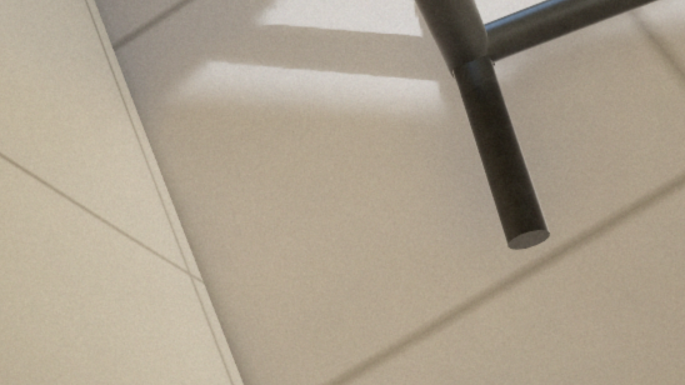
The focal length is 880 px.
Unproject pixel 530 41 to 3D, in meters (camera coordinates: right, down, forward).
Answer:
(0.147, -0.118, 0.686)

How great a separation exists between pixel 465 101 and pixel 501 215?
101mm

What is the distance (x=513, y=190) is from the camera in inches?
24.89

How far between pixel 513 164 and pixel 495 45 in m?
0.105

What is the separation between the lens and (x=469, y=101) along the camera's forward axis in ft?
2.215

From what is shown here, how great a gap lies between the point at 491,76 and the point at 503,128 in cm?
4.8

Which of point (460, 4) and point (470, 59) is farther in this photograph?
point (470, 59)

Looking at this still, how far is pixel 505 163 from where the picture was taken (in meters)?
0.642

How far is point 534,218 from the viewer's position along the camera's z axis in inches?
24.47

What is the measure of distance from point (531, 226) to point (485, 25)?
6.90 inches

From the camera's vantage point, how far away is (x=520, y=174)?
63.8 centimetres

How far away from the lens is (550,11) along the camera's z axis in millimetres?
676

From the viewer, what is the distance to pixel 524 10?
68.7cm

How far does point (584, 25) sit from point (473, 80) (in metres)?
0.097

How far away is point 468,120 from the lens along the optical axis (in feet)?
2.242

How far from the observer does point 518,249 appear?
0.643m

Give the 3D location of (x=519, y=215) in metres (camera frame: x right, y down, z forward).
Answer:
(0.126, 0.017, 0.623)

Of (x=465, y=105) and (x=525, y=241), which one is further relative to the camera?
(x=465, y=105)

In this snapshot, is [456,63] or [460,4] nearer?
[460,4]

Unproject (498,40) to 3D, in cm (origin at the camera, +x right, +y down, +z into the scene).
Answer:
(12.1, -11.9, 68.6)

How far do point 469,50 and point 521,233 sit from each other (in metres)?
0.151
